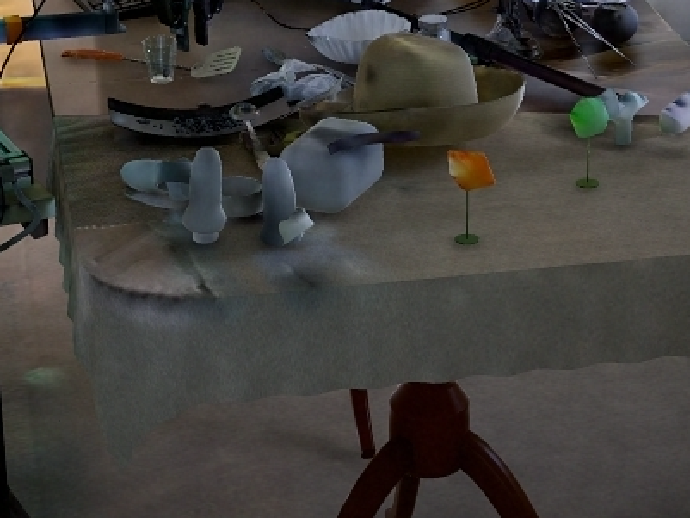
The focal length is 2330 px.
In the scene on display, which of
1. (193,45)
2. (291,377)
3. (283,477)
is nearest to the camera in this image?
(291,377)

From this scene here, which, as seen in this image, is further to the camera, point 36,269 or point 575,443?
point 36,269

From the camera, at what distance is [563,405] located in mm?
4226

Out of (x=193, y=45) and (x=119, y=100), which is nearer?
(x=119, y=100)

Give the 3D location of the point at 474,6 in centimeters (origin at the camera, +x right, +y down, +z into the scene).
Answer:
(21.6, -42.4, 390.2)

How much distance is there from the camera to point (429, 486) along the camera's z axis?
397.1 centimetres

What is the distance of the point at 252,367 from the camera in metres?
2.918

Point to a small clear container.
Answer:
(160, 66)

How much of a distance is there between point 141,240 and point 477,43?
0.789 meters

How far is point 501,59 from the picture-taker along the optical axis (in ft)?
11.723

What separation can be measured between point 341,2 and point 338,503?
84.2 centimetres

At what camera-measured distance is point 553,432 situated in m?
4.134

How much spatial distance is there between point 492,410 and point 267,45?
870 mm

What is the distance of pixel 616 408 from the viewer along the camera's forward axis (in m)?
4.212

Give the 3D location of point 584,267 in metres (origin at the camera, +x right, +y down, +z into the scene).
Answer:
(0.304, 0.011, 2.957)

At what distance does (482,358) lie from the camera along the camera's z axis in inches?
117.16

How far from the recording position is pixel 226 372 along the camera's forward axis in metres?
2.916

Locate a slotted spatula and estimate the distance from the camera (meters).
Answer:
[198,67], 3.620 meters

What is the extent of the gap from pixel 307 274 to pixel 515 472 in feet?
3.848

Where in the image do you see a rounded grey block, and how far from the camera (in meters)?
[332, 154], 3.071 meters
